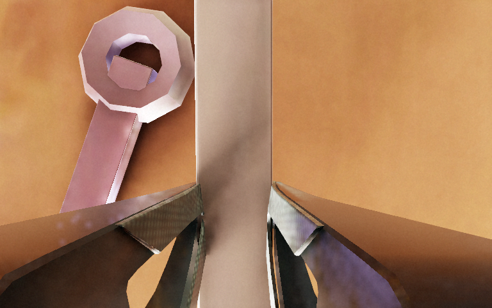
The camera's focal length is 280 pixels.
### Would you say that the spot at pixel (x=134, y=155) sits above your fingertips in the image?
Yes.

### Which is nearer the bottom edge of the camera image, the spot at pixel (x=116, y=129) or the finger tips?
The finger tips are nearer the bottom of the camera image than the spot at pixel (x=116, y=129).

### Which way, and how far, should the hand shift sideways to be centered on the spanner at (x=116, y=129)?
Just about 7 centimetres left.

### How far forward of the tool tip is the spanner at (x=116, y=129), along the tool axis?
8 centimetres.

